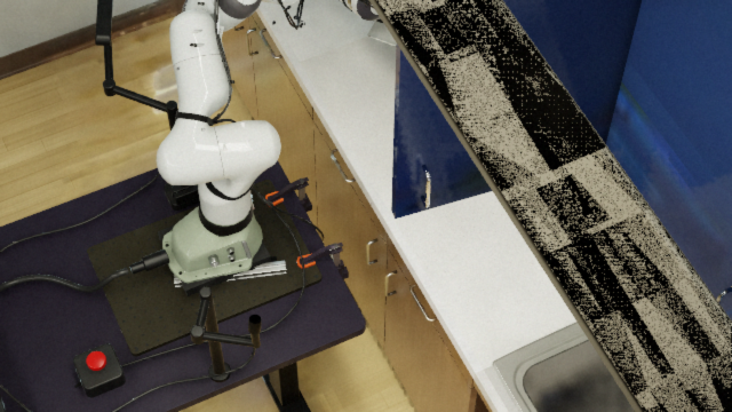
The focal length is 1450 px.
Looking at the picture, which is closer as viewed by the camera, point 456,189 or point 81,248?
point 456,189

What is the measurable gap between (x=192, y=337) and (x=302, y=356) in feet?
1.43

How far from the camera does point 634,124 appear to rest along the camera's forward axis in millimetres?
2585

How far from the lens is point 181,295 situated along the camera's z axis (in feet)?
10.59

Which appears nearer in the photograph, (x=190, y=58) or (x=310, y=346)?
(x=190, y=58)

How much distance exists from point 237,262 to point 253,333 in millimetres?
509

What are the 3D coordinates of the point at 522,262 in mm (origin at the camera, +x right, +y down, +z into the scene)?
(359, 130, 3331)

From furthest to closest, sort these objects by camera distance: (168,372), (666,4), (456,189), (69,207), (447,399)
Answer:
1. (447,399)
2. (69,207)
3. (168,372)
4. (456,189)
5. (666,4)

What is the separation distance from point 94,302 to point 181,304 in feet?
0.65

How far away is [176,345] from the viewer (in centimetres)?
317.5

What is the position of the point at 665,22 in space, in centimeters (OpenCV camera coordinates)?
(48.4, -29.7, 234.1)

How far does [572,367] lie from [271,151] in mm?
882

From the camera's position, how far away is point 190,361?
10.347ft

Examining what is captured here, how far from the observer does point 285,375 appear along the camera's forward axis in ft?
12.54

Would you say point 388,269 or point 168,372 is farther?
point 388,269

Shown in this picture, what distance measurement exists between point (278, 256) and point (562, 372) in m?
0.69

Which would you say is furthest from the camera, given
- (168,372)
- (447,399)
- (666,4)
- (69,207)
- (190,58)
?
(447,399)

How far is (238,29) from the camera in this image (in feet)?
13.58

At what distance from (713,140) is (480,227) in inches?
42.99

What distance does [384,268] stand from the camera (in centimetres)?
369.7

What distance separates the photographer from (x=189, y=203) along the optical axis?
3362 millimetres

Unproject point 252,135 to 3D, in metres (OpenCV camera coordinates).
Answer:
(-0.232, -0.143, 2.945)

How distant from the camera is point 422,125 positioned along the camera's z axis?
8.192 ft
